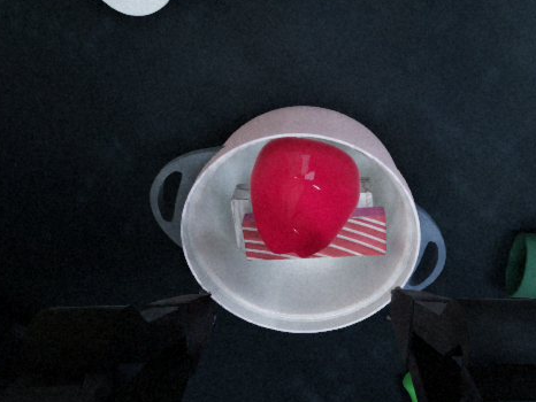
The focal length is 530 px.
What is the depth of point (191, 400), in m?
0.395
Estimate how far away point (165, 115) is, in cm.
28.8
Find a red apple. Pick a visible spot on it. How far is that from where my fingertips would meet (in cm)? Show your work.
Where the fingertips would meet: pixel (301, 306), depth ~ 19.6 cm
Red apple: pixel (284, 202), depth ~ 23.2 cm
Ahead = object depth - fingertip depth = 23.2 - 19.6 = 3.6 cm
Right of the fingertips ~ -0.9 cm
Down from the fingertips ~ -3.7 cm
Total distance = sqrt(ahead**2 + right**2 + down**2) = sqrt(3.6**2 + (-0.9)**2 + (-3.7)**2) = 5.2 cm
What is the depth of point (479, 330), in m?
0.118
